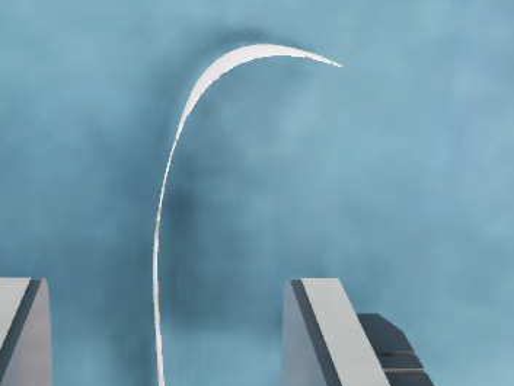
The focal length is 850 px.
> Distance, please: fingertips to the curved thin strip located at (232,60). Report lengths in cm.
Approx. 4.2cm
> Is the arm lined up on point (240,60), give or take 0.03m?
Nope
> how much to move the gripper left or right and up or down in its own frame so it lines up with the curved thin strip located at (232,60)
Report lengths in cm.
Right: 0.9cm, up: 3.8cm
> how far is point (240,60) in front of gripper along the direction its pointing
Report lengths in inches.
Approx. 0.4in
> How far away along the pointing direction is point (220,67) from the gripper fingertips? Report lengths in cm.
Approx. 1.3cm
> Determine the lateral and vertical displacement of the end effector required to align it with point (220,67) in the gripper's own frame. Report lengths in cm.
Right: 0.7cm, up: 3.8cm
